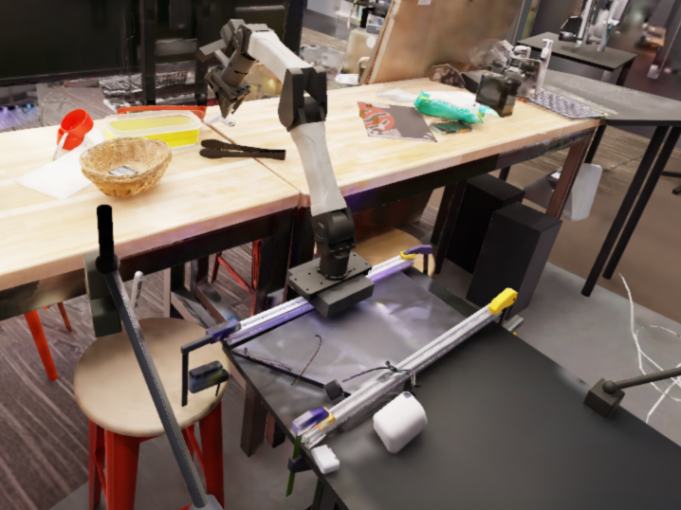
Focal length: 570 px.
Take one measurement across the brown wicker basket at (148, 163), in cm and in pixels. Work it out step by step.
True size: about 18.2 cm
Edges: (79, 158), (167, 158)
Apparent size = 167 - 79 = 88 px
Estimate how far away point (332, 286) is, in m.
1.227
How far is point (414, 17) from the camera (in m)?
2.118
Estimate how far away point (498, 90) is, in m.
2.022
